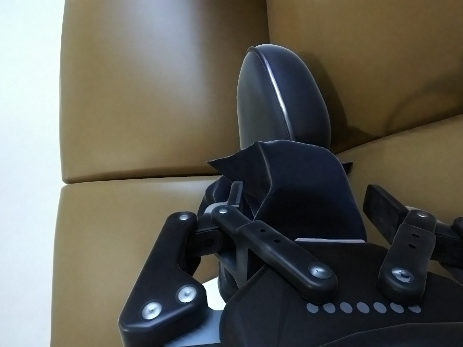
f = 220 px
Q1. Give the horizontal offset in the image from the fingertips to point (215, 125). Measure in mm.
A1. left by 116 mm

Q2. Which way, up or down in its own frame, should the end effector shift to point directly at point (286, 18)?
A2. up

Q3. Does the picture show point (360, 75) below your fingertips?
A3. no

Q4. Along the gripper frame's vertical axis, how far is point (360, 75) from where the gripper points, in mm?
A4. up by 79 mm

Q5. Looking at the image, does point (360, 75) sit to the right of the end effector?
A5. yes

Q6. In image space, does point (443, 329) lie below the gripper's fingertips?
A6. yes

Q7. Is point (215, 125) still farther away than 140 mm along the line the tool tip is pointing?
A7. yes

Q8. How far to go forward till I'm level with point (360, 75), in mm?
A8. 71 mm

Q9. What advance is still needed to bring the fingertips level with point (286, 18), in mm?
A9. 272 mm

